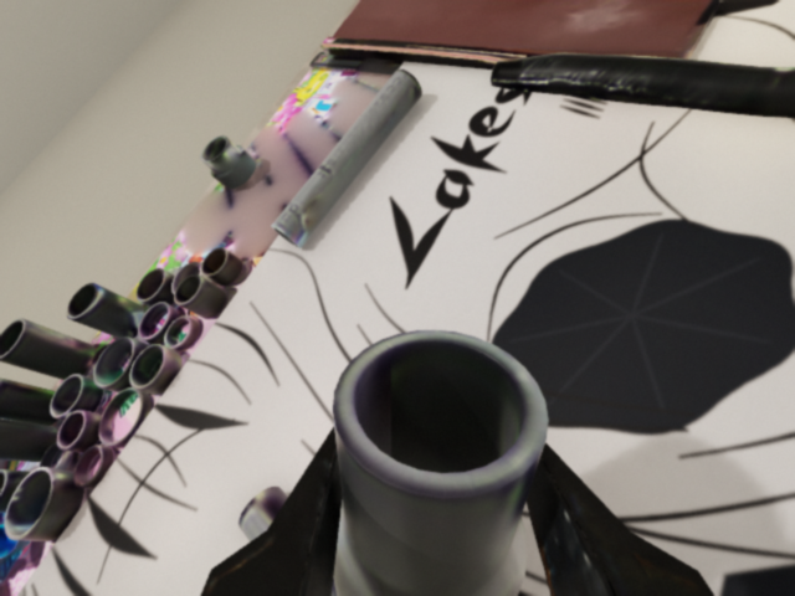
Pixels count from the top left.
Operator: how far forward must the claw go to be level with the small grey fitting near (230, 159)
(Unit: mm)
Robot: It's 232 millimeters.
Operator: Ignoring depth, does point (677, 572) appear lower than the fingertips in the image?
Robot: Yes.
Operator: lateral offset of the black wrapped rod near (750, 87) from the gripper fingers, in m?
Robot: About 0.138 meters to the right, I think.
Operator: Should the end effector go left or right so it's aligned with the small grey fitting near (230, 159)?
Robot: Should be left.
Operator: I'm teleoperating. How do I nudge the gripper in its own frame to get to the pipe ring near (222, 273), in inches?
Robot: You'd move 4.5 inches to the left, 1.1 inches down and 6.4 inches forward.
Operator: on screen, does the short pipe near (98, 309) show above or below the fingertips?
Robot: The short pipe near (98, 309) appears above the fingertips in the shot.
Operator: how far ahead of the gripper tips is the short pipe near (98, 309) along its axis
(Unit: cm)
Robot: Roughly 15.7 centimeters.
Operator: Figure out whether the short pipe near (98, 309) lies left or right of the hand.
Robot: Left.
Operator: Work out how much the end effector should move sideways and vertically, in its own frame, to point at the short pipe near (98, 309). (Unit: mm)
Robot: The alignment correction needed for the short pipe near (98, 309) in the end effector's frame is 191 millimeters to the left and 51 millimeters down.
